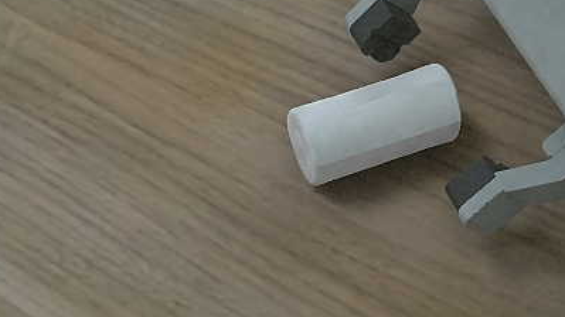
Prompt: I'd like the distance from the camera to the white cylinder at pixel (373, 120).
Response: 15.2 inches

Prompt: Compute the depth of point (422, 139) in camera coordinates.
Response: 15.6 inches

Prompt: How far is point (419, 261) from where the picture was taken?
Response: 15.4 inches

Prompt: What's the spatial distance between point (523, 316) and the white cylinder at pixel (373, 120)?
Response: 3.1 inches

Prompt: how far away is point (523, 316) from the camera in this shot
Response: 14.8 inches

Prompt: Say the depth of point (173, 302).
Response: 15.3 inches

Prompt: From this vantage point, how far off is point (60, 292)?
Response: 15.6 inches

